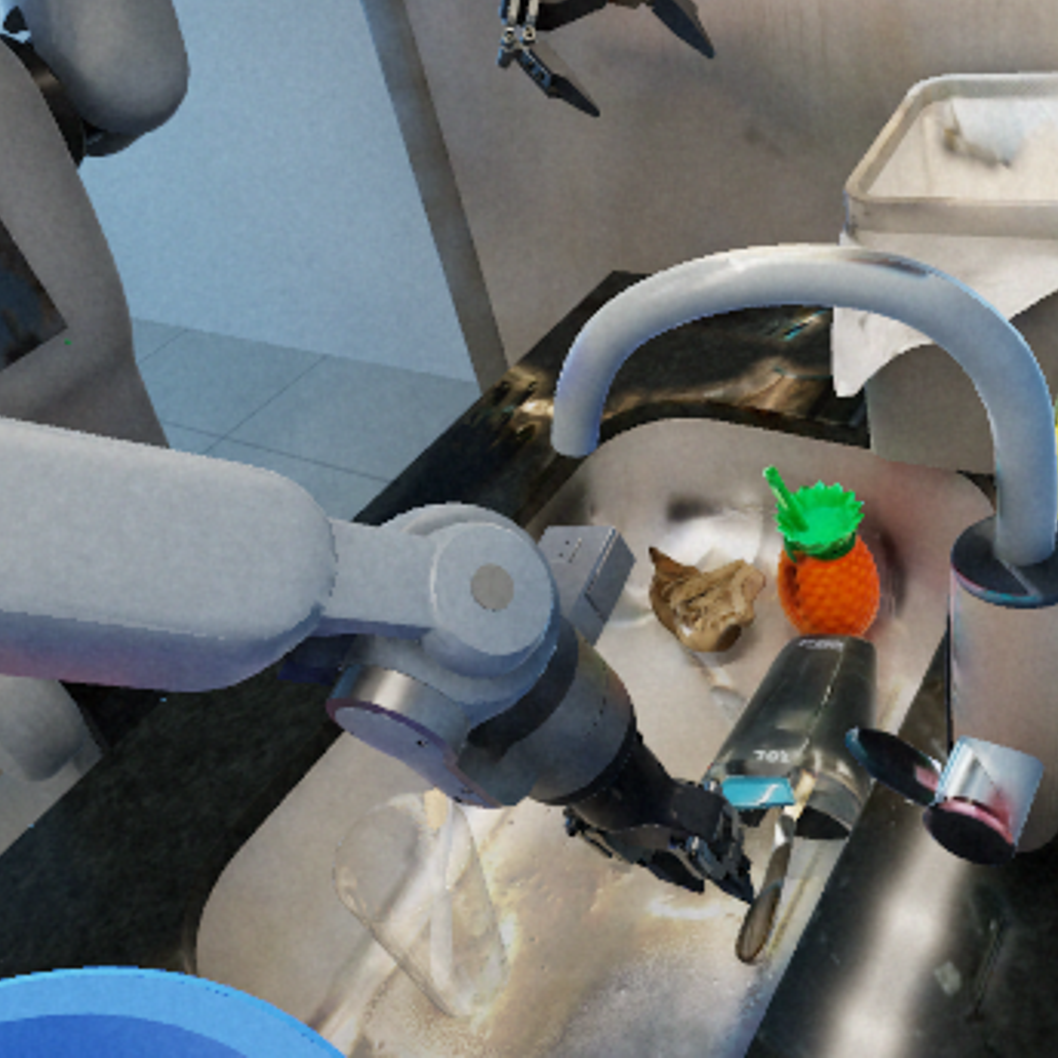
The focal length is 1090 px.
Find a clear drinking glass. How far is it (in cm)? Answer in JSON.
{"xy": [382, 899], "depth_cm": 67.4}
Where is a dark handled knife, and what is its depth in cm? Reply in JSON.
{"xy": [751, 927], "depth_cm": 68.5}
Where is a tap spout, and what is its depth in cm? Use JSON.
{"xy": [1025, 472], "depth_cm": 41.7}
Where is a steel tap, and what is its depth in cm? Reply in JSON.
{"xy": [985, 699], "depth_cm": 48.2}
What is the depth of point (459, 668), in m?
0.428
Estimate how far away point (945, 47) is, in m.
0.819
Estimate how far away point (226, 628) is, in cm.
37.4
